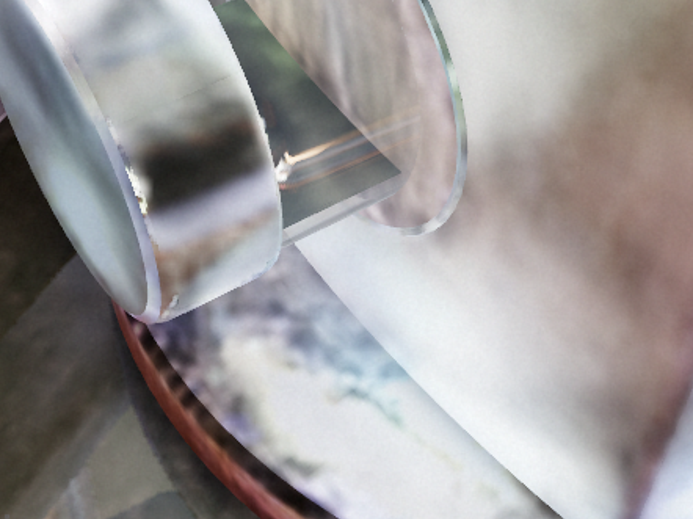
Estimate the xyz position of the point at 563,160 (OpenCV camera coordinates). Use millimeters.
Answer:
(22, -10, 140)

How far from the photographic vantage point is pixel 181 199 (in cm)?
14.3

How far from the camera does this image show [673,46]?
0.12 m

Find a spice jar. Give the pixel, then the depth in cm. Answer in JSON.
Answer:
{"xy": [156, 68], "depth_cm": 14.0}

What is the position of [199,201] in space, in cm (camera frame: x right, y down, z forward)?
(-1.5, -0.6, 14.4)

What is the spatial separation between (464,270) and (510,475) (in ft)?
0.11

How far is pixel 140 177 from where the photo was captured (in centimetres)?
14.0

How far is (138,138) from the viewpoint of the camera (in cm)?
13.9

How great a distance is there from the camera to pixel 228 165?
0.14m

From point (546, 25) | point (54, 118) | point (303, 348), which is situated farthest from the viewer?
point (303, 348)

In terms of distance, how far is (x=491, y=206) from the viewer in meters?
0.15

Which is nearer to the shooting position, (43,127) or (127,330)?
(43,127)

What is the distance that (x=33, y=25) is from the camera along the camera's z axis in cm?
14.3

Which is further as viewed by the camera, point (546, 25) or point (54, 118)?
point (54, 118)

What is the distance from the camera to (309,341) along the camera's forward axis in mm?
196

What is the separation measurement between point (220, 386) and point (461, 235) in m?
0.05

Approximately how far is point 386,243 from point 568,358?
3.2 centimetres

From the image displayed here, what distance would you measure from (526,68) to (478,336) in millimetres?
43
